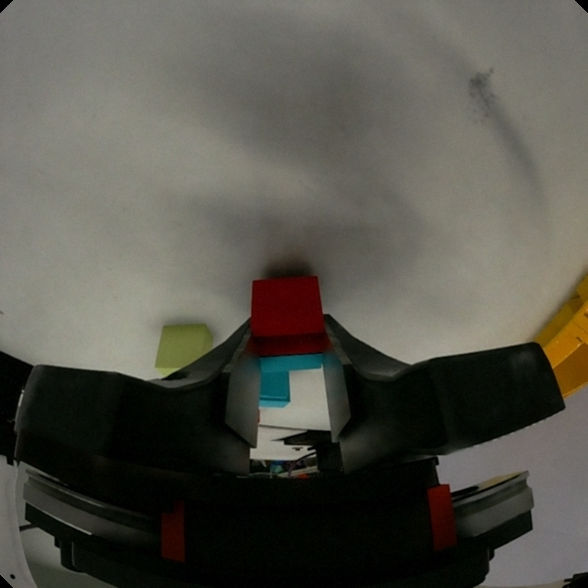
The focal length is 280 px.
Q1. Which object lies further away from the lens, the spot at pixel x=555, y=282 or the spot at pixel x=478, y=206?
A: the spot at pixel x=555, y=282
B: the spot at pixel x=478, y=206
A1. A

Q2. How far apart, point to point, are the teal toy brick near x=312, y=363 and the spot at pixel x=400, y=124?
A: 2.6 centimetres
B: 11.6 centimetres
C: 5.4 centimetres
A2. B

Q3. What distance is the spot at pixel x=203, y=83 from the camera at?
A: 6.8 centimetres
B: 3.5 centimetres
A3. A

Q4. Can you tell me which is farther away, the spot at pixel x=400, y=124 or the teal toy brick near x=312, y=363?
A: the spot at pixel x=400, y=124
B: the teal toy brick near x=312, y=363
A4. B

Q5. Say the depth of the spot at pixel x=224, y=357.
A: 8.7 centimetres
B: 19.1 centimetres
A5. A

